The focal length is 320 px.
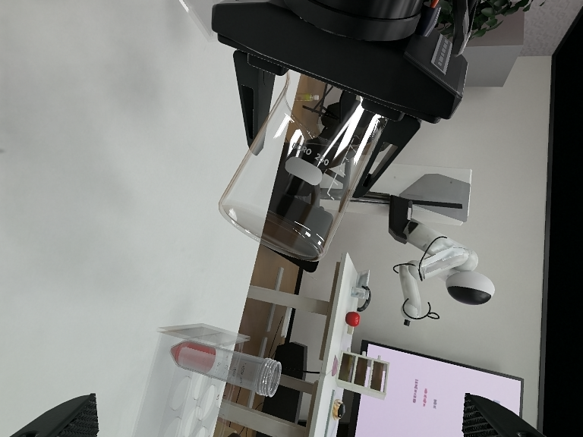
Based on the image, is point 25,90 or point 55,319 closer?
point 25,90

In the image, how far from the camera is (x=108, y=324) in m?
0.26

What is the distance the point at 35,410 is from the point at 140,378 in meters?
0.10

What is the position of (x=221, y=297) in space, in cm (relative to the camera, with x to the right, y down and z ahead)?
(-9.3, 10.5, 42.8)

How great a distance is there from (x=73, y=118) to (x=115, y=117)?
3.3 cm

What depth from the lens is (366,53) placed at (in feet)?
0.43

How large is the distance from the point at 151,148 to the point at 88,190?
0.224ft

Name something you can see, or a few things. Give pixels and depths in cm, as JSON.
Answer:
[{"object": "test tube", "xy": [252, 367], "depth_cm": 28.9}]

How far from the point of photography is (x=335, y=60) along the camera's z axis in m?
0.14

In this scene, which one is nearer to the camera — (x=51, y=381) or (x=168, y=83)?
(x=51, y=381)

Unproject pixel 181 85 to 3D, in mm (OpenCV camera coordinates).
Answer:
(-103, -125, 302)

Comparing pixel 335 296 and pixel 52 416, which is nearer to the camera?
pixel 52 416

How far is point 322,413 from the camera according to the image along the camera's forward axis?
149.8cm

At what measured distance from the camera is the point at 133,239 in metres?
0.27

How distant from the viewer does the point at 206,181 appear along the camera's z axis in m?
0.36

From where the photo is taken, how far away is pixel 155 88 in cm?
27.2

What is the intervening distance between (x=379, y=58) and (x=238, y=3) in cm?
6.7

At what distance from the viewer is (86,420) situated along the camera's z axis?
0.258ft
